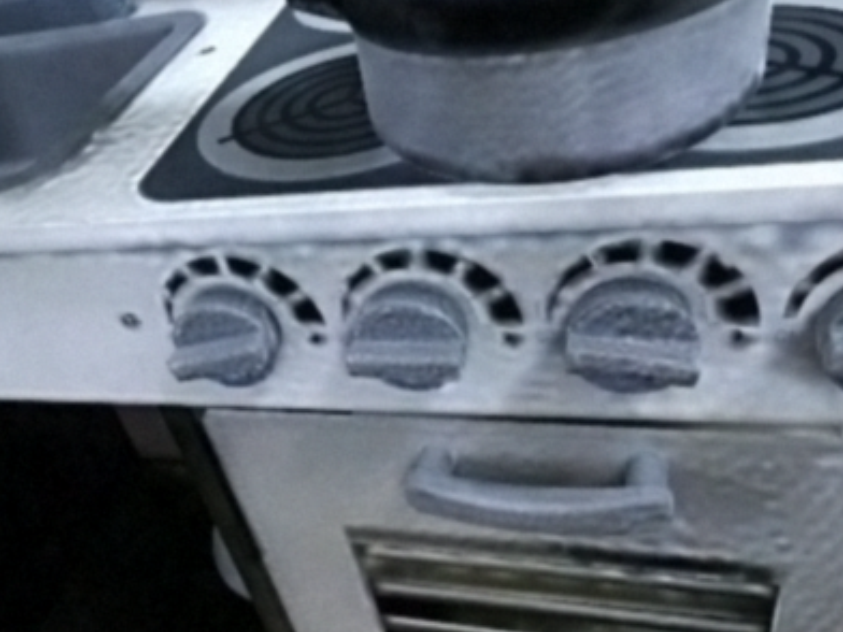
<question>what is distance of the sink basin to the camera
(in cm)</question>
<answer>around 47 cm</answer>
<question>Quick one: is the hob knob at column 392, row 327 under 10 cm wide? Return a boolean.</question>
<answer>true</answer>
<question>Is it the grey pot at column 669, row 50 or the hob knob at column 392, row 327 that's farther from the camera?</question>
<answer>the hob knob</answer>
